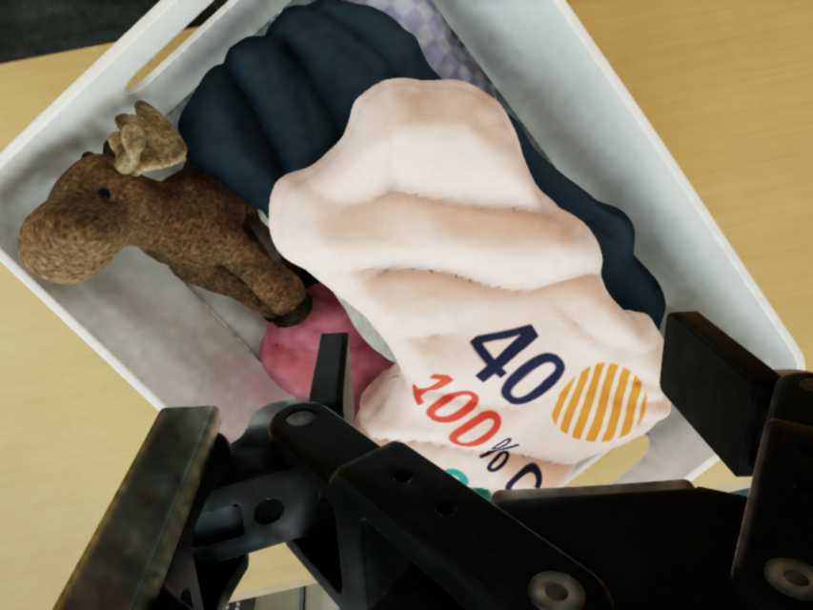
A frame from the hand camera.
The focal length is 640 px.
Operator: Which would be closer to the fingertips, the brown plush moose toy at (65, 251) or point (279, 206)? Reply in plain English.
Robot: Closer one's point (279, 206).
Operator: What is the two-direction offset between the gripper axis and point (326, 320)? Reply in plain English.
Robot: To center point (326, 320) on the tool axis, the gripper moves 6.6 cm to the left and 9.9 cm down.
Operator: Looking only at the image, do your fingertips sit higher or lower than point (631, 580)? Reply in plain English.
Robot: In the image, the fingertips appear higher than point (631, 580).
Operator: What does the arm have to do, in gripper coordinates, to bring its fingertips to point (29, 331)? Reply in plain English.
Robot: The TCP reaches point (29, 331) after a tool-frame translation of 29.5 cm to the left, 12.3 cm down and 29.3 cm forward.
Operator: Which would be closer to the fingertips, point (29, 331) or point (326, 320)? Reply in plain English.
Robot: Closer one's point (326, 320).
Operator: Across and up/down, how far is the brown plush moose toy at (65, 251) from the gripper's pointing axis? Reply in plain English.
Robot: It's 17.6 cm to the left and 1.3 cm down.
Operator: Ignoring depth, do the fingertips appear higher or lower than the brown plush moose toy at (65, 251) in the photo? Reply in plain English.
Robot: The fingertips are lower in the photo.
